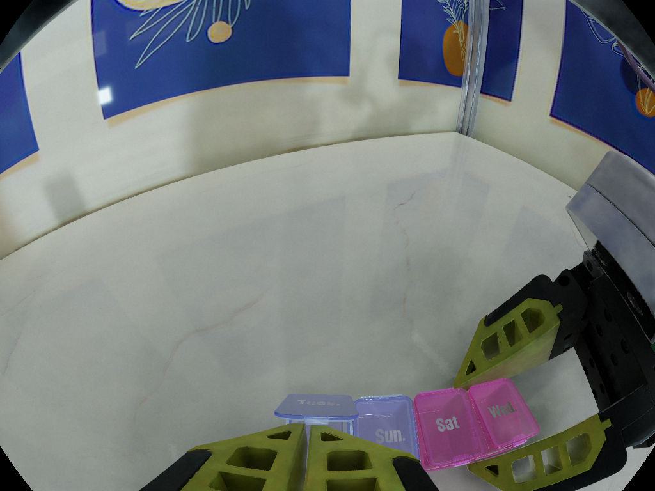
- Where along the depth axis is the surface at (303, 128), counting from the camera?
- 440 mm
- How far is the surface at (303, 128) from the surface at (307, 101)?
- 49 mm
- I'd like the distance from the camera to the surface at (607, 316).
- 60 mm
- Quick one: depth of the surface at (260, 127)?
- 400 mm
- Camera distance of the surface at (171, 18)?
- 224 mm
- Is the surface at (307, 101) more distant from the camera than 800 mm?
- No
